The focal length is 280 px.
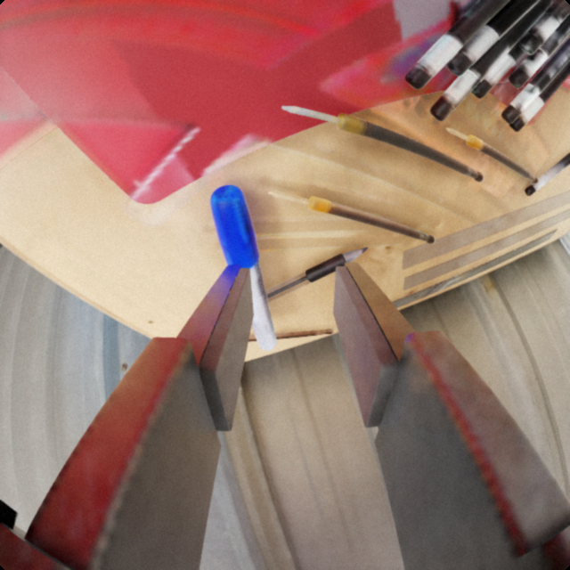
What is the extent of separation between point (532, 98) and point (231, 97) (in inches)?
5.08

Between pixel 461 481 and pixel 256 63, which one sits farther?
pixel 256 63

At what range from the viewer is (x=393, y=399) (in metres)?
0.043

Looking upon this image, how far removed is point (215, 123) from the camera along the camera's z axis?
0.239ft

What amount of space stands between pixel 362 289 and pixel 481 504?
5.5cm

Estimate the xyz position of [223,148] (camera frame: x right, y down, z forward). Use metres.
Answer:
(-0.020, -0.045, 0.082)

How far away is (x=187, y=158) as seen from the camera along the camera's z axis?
0.081 m

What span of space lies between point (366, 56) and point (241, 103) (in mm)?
42

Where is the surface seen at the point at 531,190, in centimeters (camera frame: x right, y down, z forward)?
(18.9, -7.3, 14.2)

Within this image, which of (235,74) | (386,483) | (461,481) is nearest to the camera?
(461,481)

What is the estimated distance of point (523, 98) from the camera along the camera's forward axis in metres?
0.069

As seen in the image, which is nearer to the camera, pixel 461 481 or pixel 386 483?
pixel 461 481

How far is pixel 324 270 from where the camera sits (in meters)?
0.160

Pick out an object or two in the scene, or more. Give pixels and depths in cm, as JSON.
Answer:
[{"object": "black pencil", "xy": [531, 93], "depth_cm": 6.5}, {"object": "gel pen", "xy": [300, 278], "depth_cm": 16.5}, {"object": "translucent strip", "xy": [447, 247], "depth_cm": 19.0}, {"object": "pen refill", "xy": [389, 138], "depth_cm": 8.5}]

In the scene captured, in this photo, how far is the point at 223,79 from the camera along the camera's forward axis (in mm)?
61

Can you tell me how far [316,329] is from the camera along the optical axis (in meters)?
0.267

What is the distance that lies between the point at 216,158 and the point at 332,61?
4.9 cm

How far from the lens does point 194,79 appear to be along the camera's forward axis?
2.30 inches
